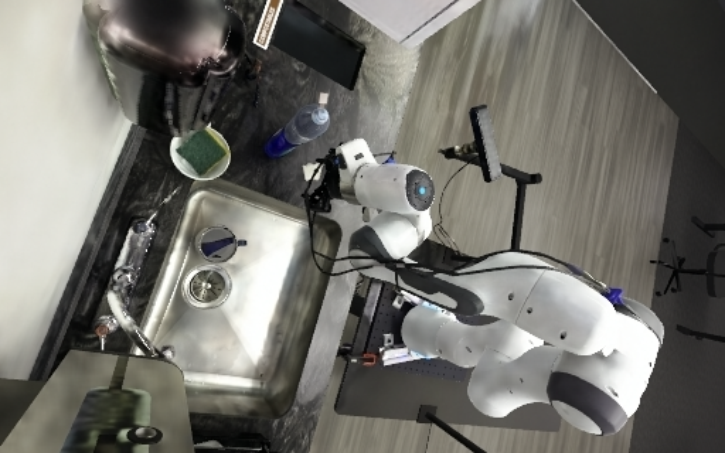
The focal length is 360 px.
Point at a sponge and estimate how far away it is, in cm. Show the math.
Pixel: (206, 156)
Endpoints: (189, 163), (217, 137)
Span in pixels = sqrt((217 - 189)^2 + (163 - 137)^2) = 38 px
Real span: about 8.4 cm
Distance = focal length * real span / span in pixels = 360 * 8.4 / 38 = 79.6 cm
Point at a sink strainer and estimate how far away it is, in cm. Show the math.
Pixel: (214, 283)
Endpoints: (207, 270), (207, 301)
Span in pixels = 301 - 270 = 31 px
Real span: about 8.3 cm
Distance = focal length * real span / span in pixels = 360 * 8.3 / 31 = 96.4 cm
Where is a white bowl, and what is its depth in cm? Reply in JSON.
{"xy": [176, 140], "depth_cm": 75.7}
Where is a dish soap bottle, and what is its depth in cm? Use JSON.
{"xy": [313, 122], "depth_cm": 68.8}
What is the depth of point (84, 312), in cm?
71.1
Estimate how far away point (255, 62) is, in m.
0.817
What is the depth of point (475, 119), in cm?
79.3
